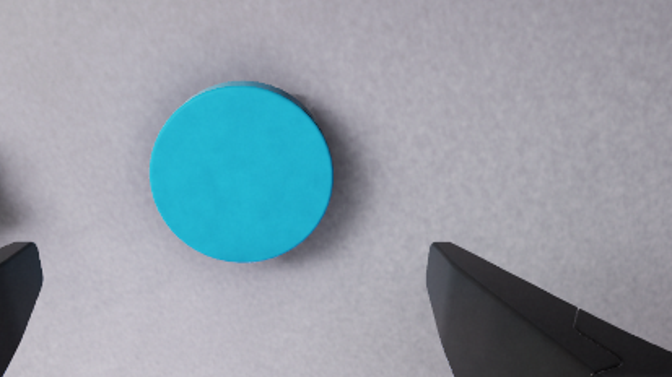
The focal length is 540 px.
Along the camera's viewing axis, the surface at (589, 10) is 16.7 cm out.
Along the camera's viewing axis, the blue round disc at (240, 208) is 15.7 cm out.
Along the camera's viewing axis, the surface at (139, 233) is 17.2 cm out.
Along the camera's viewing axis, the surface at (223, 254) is 16.1 cm out.
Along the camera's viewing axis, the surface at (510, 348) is 8.5 cm out.
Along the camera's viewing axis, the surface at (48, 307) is 17.6 cm out.
